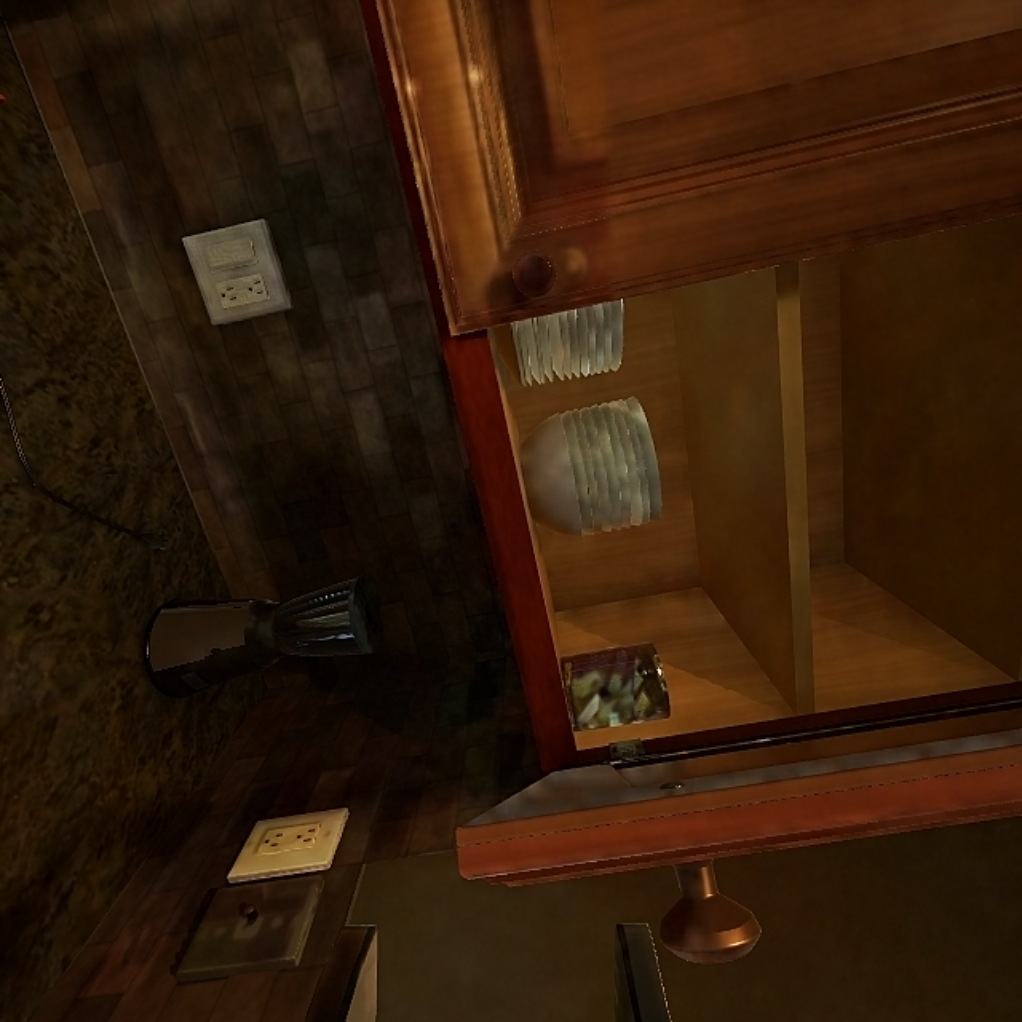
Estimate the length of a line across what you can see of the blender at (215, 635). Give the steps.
Real size ≈ 11.8 cm
Edge pixels: (215, 599), (215, 686)
Size in the image = 686 − 599 = 87 px
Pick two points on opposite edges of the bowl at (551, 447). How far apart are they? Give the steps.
Real size ≈ 13.0 cm
Edge pixels: (538, 425), (559, 532)
Size in the image = √((559 − 538)² + (532 − 425)²) = 109 px
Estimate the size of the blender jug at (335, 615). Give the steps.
Real size ≈ 14.2 cm
Edge pixels: (274, 618), (383, 614)
Size in the image = √((383 − 274)² + (618 − 614)²) = 109 px
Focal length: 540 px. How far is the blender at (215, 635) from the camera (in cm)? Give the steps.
Depth = focal length × real size / size in the image = 540 × 11.8 / 87 = 73.2 cm
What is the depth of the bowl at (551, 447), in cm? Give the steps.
Depth = focal length × real size / size in the image = 540 × 13.0 / 109 = 64.4 cm
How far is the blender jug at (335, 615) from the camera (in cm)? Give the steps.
Depth = focal length × real size / size in the image = 540 × 14.2 / 109 = 70.3 cm
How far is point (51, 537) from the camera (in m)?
0.61
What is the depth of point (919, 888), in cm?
46.2
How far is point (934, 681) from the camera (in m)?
0.60
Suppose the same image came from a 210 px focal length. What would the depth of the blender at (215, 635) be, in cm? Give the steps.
Depth = focal length × real size / size in the image = 210 × 11.8 / 87 = 28.5 cm
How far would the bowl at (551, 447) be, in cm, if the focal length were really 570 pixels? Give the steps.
Depth = focal length × real size / size in the image = 570 × 13.0 / 109 = 68.0 cm
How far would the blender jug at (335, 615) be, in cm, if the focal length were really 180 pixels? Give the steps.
Depth = focal length × real size / size in the image = 180 × 14.2 / 109 = 23.4 cm
